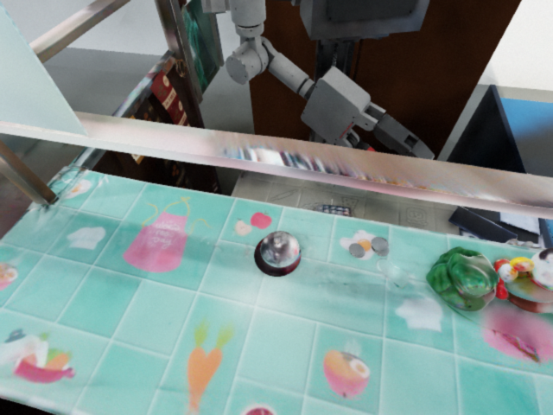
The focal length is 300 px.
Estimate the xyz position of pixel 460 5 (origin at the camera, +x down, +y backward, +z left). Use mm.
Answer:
(-827, -1250, -756)

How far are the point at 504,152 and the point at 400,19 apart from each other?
76.1cm

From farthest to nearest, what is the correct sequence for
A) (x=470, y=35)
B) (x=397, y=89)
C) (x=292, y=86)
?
1. (x=397, y=89)
2. (x=470, y=35)
3. (x=292, y=86)

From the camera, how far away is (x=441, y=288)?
0.459 m

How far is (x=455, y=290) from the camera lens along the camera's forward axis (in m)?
0.451

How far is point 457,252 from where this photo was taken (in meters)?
0.492

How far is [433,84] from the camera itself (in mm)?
1524

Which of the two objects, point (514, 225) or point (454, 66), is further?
point (454, 66)

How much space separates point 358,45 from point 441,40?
36.3 centimetres

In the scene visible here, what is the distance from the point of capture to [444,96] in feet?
5.116

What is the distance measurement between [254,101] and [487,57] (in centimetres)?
118.4

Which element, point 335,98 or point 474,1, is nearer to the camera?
point 335,98

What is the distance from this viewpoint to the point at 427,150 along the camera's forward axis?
653mm

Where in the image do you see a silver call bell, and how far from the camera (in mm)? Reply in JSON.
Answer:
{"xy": [272, 254], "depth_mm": 487}

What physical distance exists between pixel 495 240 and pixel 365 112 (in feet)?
1.641

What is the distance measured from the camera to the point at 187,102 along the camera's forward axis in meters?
1.096

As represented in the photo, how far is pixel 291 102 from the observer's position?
1.791 metres

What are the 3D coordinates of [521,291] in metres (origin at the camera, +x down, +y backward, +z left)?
(0.120, -0.435, -0.349)
